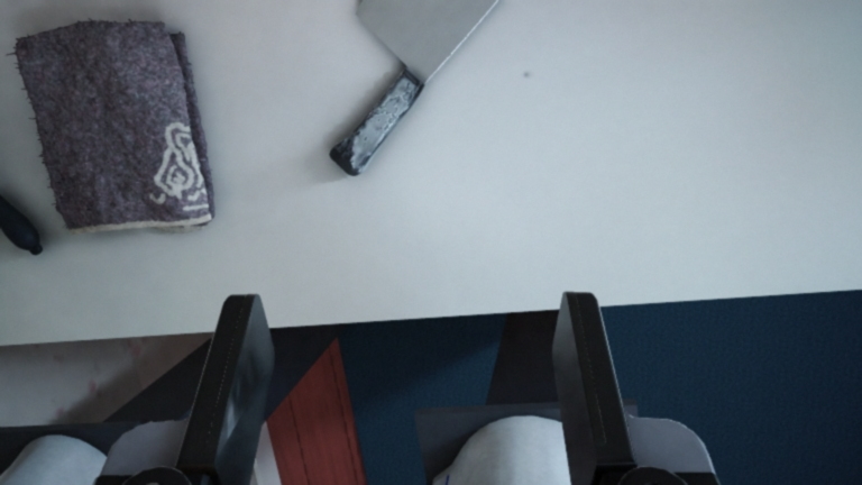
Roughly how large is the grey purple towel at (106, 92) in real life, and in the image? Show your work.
True span ~ 18.0 cm
Edge pixels: (89, 17), (137, 227)
Span in pixels = sqrt((137 - 89)**2 + (227 - 17)**2) = 215 px
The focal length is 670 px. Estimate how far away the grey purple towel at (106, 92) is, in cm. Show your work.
Depth = focal length * true span / span in pixels = 670 * 18.0 / 215 = 56.1 cm
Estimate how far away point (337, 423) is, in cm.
155.7
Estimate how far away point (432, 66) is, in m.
0.54
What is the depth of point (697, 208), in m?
0.54
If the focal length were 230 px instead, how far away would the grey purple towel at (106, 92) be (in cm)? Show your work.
Depth = focal length * true span / span in pixels = 230 * 18.0 / 215 = 19.3 cm
